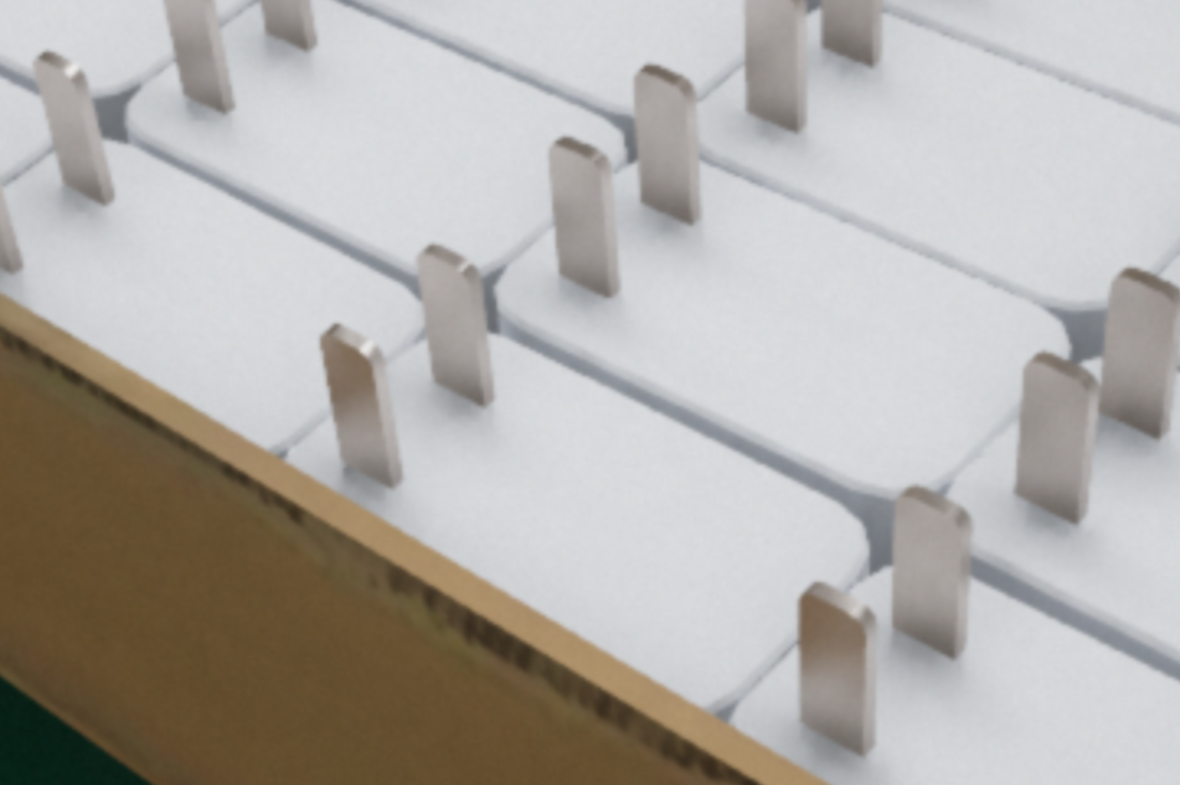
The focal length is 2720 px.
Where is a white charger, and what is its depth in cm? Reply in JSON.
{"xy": [835, 73], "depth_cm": 27.2}
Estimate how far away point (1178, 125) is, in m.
0.261
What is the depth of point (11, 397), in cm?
24.9
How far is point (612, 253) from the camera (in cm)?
25.0
